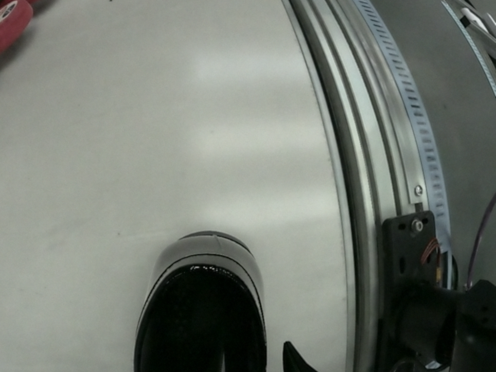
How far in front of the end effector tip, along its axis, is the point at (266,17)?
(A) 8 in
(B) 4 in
B
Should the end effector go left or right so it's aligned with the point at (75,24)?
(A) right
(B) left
B
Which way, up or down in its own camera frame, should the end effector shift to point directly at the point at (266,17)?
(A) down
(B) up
B
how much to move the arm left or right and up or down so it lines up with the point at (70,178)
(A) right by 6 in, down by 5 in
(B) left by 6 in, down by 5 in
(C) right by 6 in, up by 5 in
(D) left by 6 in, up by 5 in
D
